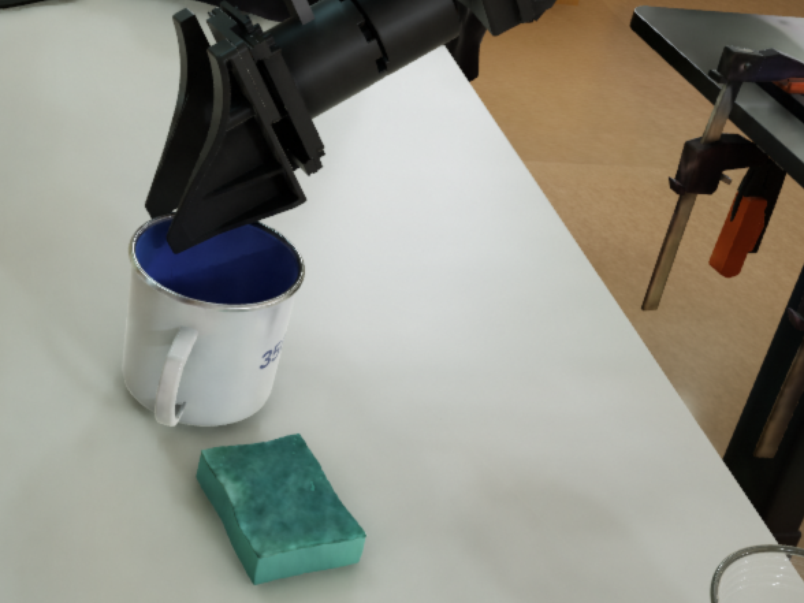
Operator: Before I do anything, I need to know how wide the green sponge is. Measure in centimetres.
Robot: ~6.0 centimeters
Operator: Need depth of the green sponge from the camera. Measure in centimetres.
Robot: ~69.0 centimeters
